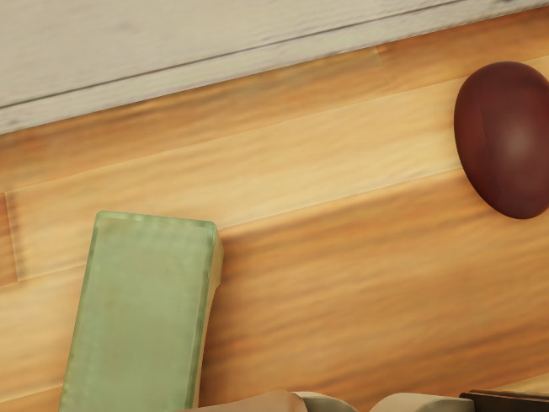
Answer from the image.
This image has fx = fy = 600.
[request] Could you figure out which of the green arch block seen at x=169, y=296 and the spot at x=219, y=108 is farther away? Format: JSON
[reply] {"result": "spot at x=219, y=108"}
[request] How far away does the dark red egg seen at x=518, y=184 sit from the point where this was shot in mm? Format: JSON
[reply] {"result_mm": 167}
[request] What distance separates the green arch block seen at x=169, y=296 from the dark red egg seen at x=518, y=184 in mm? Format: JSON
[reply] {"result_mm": 100}
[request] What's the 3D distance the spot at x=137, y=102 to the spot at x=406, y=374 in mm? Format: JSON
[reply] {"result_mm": 112}
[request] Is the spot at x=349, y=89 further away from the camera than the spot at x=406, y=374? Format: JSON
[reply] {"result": true}
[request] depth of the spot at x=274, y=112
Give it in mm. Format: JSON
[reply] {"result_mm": 184}
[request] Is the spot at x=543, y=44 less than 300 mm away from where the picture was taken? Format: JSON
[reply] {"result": true}
